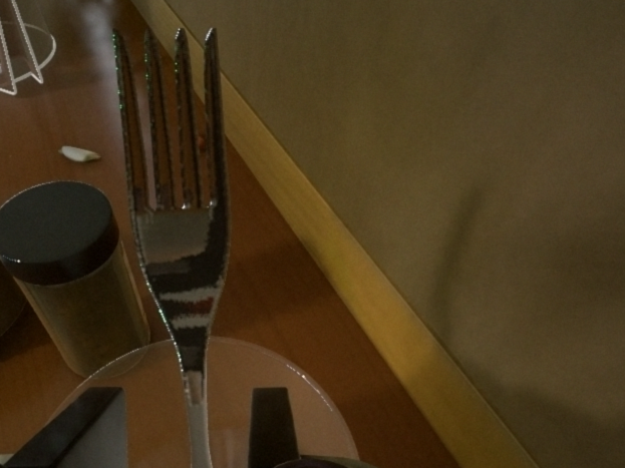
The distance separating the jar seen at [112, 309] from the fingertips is 11.5 centimeters.
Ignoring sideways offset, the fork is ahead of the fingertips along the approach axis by 1.8 centimeters.
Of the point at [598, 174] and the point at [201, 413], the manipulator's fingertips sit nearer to the point at [201, 413].
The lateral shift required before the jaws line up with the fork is 0.6 centimeters left.
